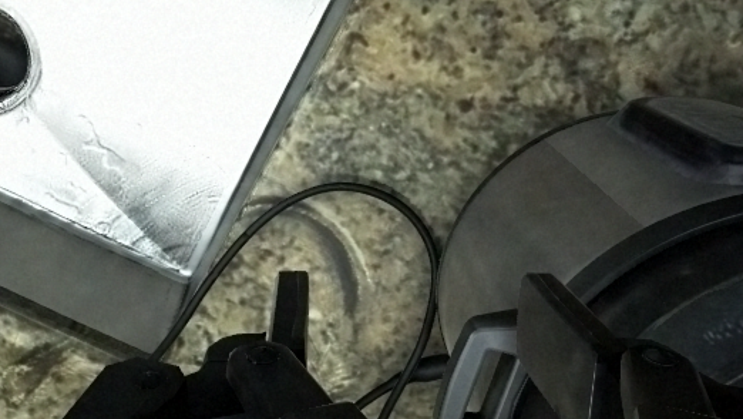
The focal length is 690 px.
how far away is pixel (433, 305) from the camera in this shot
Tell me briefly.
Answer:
Approximately 47.2 centimeters.
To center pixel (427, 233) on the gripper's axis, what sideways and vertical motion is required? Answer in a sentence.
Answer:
It's 6.8 centimeters right and 9.1 centimeters down.
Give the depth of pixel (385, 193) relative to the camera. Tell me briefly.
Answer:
Roughly 46.2 centimeters.
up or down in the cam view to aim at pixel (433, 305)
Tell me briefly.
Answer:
In the picture, down.
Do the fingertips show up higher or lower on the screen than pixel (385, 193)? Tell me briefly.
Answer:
The fingertips are lower in the photo.
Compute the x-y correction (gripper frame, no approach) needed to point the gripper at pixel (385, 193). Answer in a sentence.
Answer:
You'd move 3.7 centimeters right and 6.2 centimeters down.
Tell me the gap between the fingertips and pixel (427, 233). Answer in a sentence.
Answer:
I estimate 31.2 centimeters.
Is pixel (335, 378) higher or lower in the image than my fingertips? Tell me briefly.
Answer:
In the image, pixel (335, 378) appears lower than the fingertips.
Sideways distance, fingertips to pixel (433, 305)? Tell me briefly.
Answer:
7.1 centimeters right.
